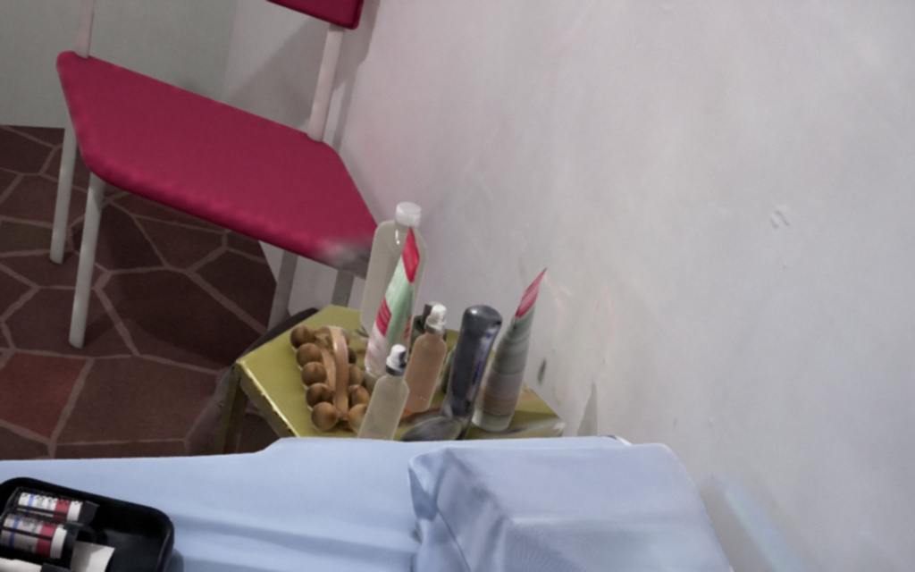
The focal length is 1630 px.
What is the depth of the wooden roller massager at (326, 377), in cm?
185.5
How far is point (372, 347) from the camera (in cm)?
183.8
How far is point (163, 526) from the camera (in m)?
1.278
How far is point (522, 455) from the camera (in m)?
1.290
